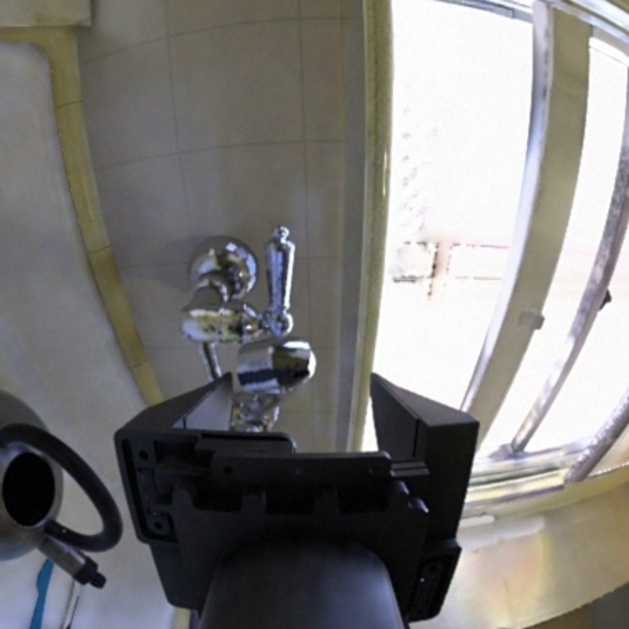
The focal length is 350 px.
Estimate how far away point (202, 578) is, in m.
0.09
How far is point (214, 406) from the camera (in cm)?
14.8
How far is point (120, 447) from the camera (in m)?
0.10
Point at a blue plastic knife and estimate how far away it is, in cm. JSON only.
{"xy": [40, 584], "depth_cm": 28.3}
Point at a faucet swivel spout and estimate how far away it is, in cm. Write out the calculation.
Position in the image: (264, 370)
Edge pixels: (238, 381), (312, 371)
Span in the image = √((312 - 238)² + (381 - 371)²) = 75 px
Actual span ≈ 3.8 cm
Depth = focal length × actual span / span in the image = 350 × 3.8 / 75 = 17.7 cm
